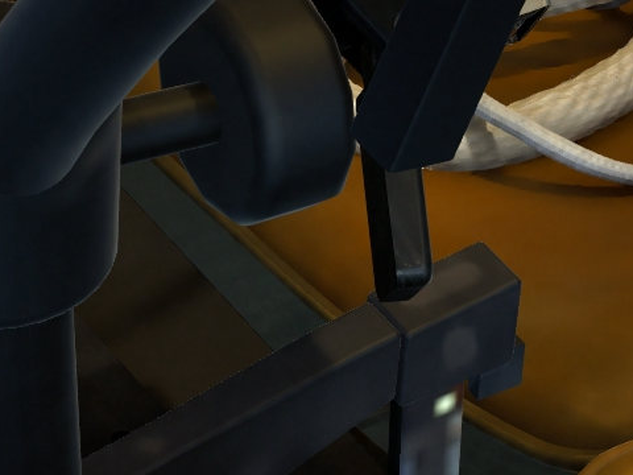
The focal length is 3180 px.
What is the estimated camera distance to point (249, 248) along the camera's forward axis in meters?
0.931

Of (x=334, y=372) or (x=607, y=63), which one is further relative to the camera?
(x=607, y=63)

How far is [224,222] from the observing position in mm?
941

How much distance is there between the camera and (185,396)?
2.283 ft

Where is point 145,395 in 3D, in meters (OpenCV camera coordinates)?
(-0.037, 0.034, 0.683)

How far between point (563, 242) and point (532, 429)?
0.079 metres

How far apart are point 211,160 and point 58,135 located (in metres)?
0.056

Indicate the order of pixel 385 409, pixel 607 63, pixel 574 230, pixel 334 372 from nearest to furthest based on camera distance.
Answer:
pixel 334 372 → pixel 574 230 → pixel 607 63 → pixel 385 409

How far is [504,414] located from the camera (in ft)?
2.777

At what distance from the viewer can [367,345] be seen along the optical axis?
2.122 feet

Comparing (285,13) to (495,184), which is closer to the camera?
(285,13)

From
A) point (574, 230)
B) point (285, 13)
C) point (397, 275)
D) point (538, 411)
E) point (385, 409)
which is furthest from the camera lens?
point (385, 409)

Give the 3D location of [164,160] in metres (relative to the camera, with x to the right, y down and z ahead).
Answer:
(-0.046, -0.023, 0.964)

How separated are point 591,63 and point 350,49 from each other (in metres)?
0.425

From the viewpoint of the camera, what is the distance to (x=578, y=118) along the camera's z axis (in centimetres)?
94.6

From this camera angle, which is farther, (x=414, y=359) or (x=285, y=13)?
(x=414, y=359)

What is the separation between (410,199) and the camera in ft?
1.823

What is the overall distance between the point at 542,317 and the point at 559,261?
3.0 cm

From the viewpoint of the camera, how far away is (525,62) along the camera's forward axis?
0.997m

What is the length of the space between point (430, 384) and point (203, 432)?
2.12 inches

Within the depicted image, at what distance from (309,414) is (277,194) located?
265mm

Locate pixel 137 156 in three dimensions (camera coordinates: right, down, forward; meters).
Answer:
(-0.022, -0.010, 0.384)

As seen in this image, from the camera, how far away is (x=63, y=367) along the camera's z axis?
1.287 ft
